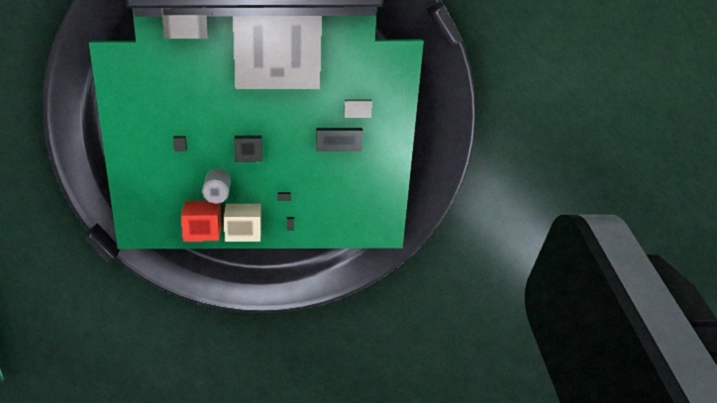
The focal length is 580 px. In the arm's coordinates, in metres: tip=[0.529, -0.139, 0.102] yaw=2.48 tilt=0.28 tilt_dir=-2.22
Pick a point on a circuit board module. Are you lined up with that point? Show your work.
Circuit board module: pixel (240, 181)
Where the gripper would land: (260, 161)
Offset right in the picture: about -0.004 m
Offset up in the picture: about -0.004 m
Picture right, in the arm's axes = (cos(yaw), sin(yaw)) = (cos(2.48), sin(2.48)) = (-0.789, 0.614)
Picture up, in the arm's axes = (-sin(yaw), cos(yaw)) = (-0.614, -0.789)
Move = offset right * picture right + offset up * picture up = -0.004 * (-0.789, 0.614) + (-0.004) * (-0.614, -0.789) = (0.006, 0.001) m
Goal = tip + move = (0.529, -0.139) + (0.006, 0.001) = (0.535, -0.138) m
Length of the move = sqrt(0.006^2 + 0.001^2) = 0.006 m
Lined up (within 0.02 m)? 0.006 < 0.02, so yes
